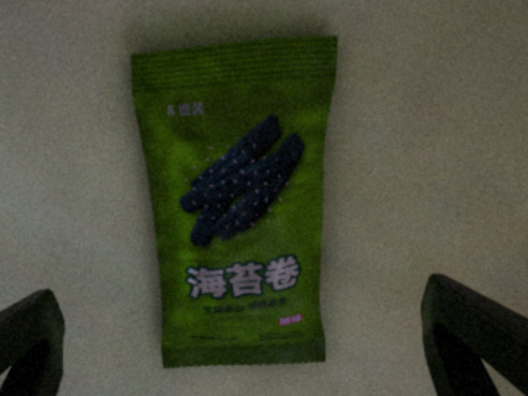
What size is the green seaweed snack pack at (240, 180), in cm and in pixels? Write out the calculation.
Real size ≈ 14.7 cm
Opposite edges: (234, 41), (248, 365)
Apparent size = √((248 - 234)² + (365 - 41)²) = 324 px
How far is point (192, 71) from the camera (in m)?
0.14
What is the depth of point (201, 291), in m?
0.16
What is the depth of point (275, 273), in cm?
15.7
